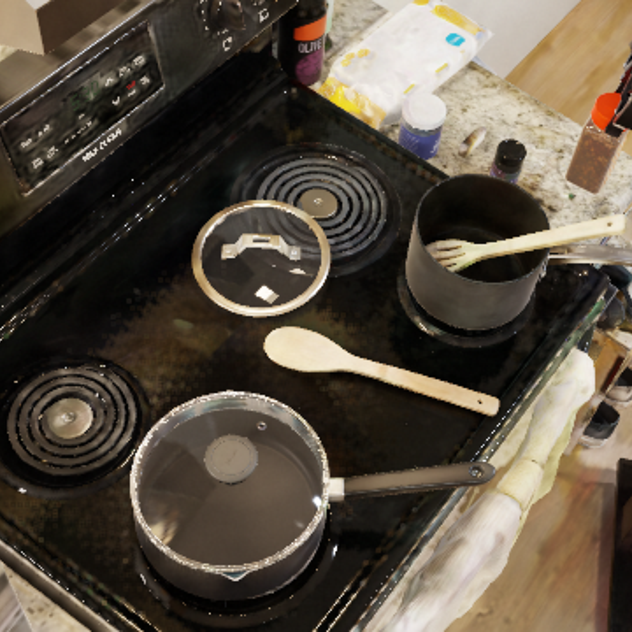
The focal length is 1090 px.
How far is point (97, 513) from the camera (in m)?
1.22
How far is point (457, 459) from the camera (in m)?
1.32
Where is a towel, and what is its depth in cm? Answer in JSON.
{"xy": [532, 467], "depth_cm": 140.4}
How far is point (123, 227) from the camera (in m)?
1.42
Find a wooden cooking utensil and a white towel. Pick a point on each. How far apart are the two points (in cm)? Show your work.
Wooden cooking utensil: pixel (320, 355), depth ≈ 136.0 cm
White towel: pixel (445, 580), depth ≈ 130.6 cm
Difference in the image plane ≈ 31.1 cm
Depth difference = 136.0 − 130.6 = 5.4 cm
Straight-line distance = √(difference in the image plane² + depth difference²) = √(31.1² + 5.4²) = 31.6 cm
